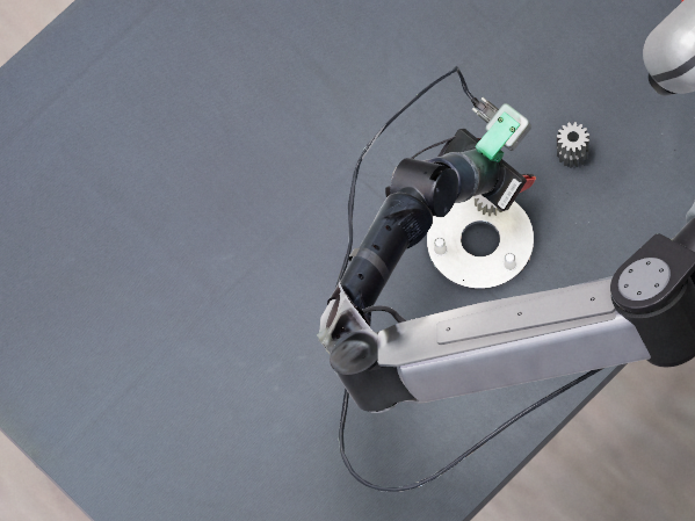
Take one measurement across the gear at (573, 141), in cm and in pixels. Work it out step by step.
True size ≈ 4.3 cm
Edges: (573, 125), (573, 158)
Size in pixels = 158 - 125 = 33 px
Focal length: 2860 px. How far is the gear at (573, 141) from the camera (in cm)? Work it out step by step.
Depth = focal length * true size / size in pixels = 2860 * 4.3 / 33 = 372.7 cm
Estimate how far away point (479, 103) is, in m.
3.551
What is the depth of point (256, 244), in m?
3.709
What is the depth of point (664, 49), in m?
3.066
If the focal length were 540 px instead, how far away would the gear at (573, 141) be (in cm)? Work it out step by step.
Depth = focal length * true size / size in pixels = 540 * 4.3 / 33 = 70.4 cm
